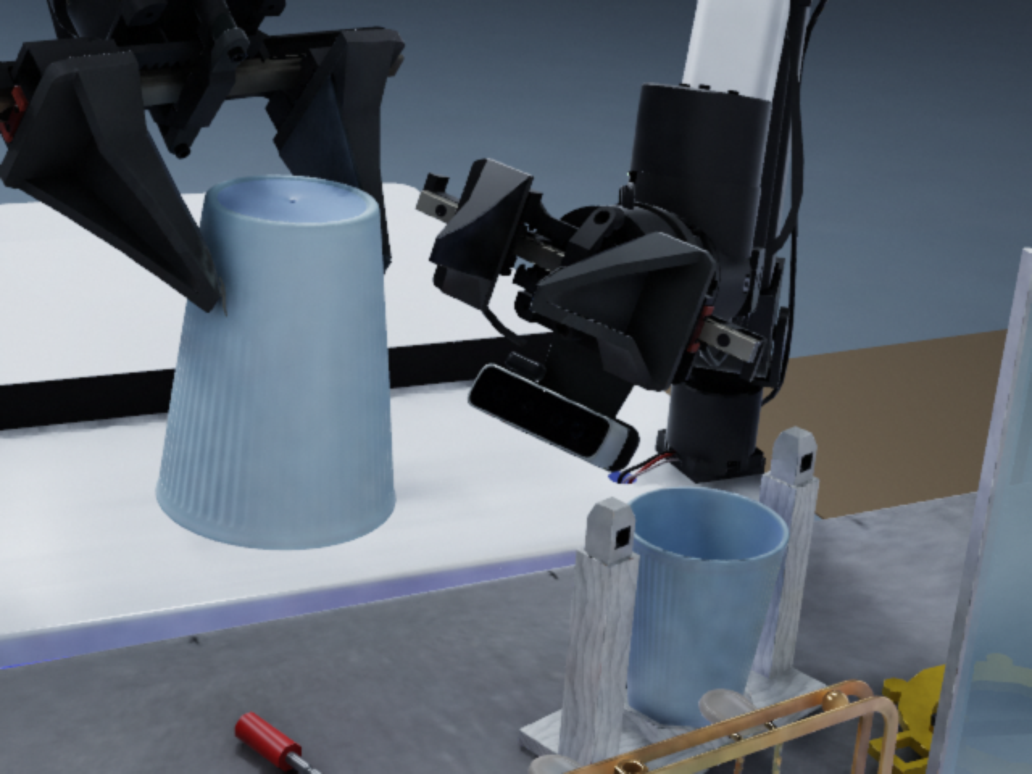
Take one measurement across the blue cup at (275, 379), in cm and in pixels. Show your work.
Real size ≈ 12.2 cm
Edges: (275, 176), (275, 549)
Size in pixels = 549 − 176 = 373 px
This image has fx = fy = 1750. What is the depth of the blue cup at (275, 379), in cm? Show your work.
Distance = focal length × real size / size in pixels = 1750 × 12.2 / 373 = 57.2 cm
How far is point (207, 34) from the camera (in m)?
0.571
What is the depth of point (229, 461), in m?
0.561
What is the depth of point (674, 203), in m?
0.784
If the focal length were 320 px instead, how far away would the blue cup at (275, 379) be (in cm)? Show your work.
Distance = focal length × real size / size in pixels = 320 × 12.2 / 373 = 10.5 cm
